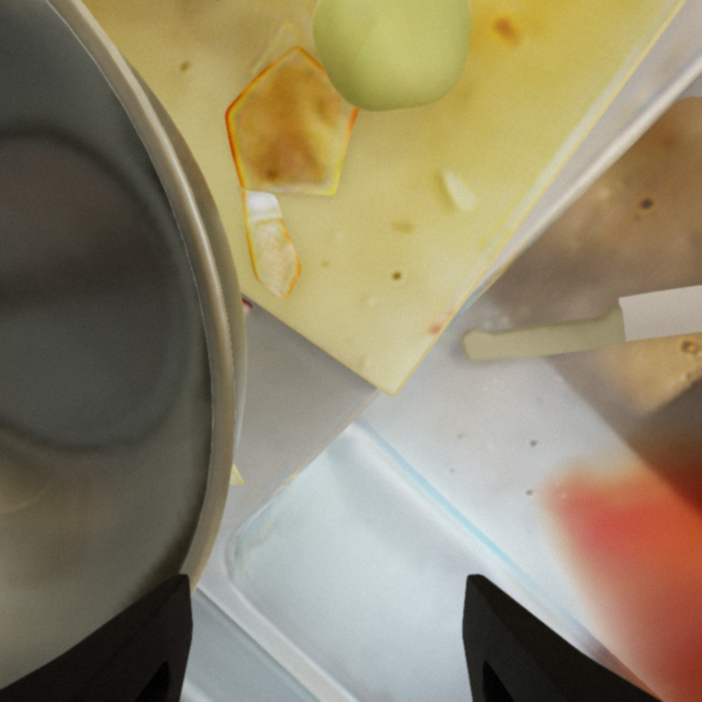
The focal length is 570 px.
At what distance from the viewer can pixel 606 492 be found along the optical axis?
22.98 inches

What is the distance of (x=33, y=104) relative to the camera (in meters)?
0.213

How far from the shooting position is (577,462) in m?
0.583

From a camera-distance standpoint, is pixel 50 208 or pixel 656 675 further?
pixel 656 675

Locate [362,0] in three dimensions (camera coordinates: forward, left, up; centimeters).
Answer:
(21.1, -0.4, 13.0)

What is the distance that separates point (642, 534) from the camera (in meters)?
0.587

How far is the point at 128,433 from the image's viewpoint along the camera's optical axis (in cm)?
24.9

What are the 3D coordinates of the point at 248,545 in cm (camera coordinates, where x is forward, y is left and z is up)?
(42.1, 7.7, -14.5)

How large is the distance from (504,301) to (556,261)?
0.060m

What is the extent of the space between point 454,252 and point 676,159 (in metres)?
0.325

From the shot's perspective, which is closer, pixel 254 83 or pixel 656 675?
pixel 254 83

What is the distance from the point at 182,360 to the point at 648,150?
17.59 inches

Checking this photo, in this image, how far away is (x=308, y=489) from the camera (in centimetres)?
52.8

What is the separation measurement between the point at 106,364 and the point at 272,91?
0.489 feet

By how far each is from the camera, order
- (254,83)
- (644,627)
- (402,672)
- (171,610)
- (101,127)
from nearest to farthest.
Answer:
(171,610)
(101,127)
(254,83)
(402,672)
(644,627)

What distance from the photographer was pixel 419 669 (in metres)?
0.462

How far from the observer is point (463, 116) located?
10.14 inches
